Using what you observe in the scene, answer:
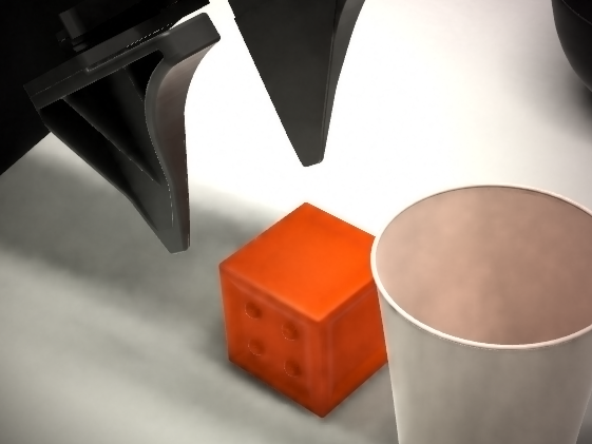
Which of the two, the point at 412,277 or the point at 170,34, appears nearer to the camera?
the point at 170,34

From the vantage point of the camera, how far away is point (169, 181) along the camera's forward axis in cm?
47.9

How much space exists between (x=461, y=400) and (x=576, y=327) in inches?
2.80

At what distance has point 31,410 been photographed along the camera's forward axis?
1.775 feet

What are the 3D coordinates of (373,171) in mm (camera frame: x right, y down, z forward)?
(39, -26, 663)

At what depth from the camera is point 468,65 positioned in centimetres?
73.8

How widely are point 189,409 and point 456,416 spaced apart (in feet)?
0.465

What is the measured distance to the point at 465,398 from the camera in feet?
1.402

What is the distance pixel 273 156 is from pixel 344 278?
173 millimetres

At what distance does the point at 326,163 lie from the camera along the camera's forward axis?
0.670m

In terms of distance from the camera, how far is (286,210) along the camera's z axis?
641 millimetres

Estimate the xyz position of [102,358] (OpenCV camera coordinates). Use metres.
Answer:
(-0.083, 0.059, 0.564)

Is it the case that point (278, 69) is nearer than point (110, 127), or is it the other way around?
point (110, 127)

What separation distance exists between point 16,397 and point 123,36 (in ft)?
0.570

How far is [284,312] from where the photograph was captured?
510mm

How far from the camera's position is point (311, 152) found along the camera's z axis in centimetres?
55.0
